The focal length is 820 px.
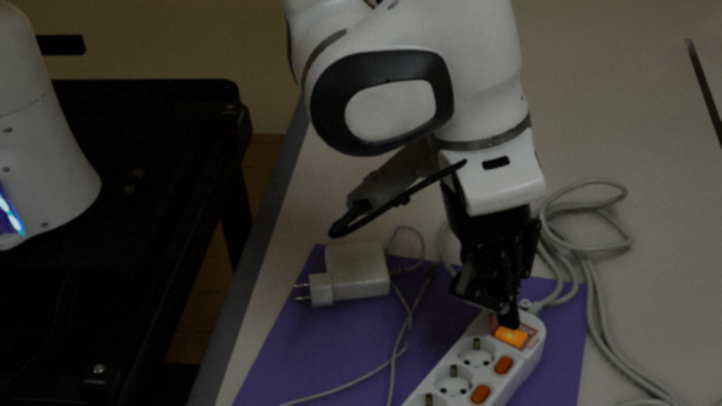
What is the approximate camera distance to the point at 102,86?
4.005ft

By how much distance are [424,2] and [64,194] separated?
1.650 ft

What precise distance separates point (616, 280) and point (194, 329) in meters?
1.176

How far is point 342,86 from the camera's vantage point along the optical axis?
1.987 feet

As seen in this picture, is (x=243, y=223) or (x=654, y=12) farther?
(x=654, y=12)

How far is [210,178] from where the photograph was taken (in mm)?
1067

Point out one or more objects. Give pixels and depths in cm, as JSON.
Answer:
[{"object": "white charger cable", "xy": [432, 266], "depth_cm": 94.3}, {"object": "tangled white cables", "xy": [540, 212], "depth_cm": 94.3}]

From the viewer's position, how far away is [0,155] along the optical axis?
854mm

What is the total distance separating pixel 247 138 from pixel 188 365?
61.3 centimetres

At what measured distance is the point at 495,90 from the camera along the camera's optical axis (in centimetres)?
63.6

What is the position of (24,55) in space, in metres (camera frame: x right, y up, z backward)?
(-0.341, 0.149, -0.827)

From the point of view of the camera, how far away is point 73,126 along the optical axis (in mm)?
1095

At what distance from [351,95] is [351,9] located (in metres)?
0.124

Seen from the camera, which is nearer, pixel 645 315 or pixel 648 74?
pixel 645 315

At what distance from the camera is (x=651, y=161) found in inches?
42.44

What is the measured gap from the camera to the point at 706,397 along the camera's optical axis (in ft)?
2.576

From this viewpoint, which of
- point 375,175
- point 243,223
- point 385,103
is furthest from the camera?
point 243,223

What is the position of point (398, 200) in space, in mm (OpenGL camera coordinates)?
(30, 2, -646)
